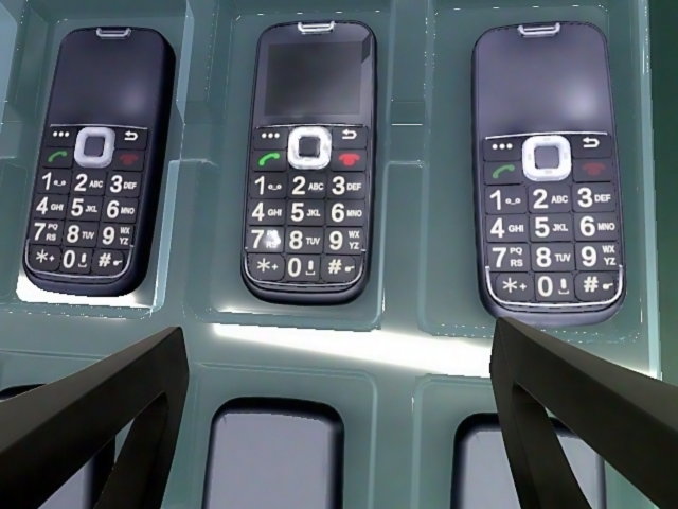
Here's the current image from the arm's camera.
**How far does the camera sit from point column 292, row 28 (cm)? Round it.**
23

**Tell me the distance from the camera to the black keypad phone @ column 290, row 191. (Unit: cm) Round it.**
22

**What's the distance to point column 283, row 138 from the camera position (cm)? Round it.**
22

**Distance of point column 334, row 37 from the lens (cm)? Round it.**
23

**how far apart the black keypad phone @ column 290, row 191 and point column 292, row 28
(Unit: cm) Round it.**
7

